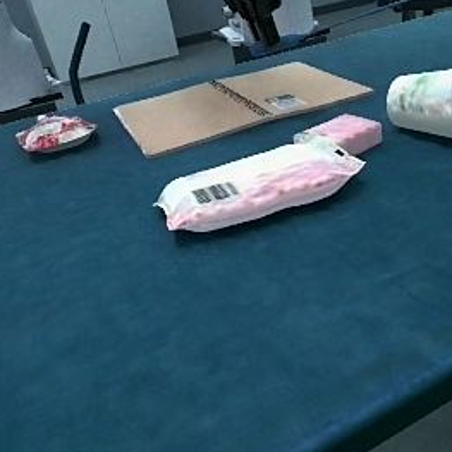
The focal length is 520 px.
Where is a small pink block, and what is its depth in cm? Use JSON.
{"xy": [348, 134], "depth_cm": 51.0}
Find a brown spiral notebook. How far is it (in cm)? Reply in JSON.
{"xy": [169, 133], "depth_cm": 62.4}
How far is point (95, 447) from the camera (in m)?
0.264
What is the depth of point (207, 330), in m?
0.329
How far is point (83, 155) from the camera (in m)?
0.608
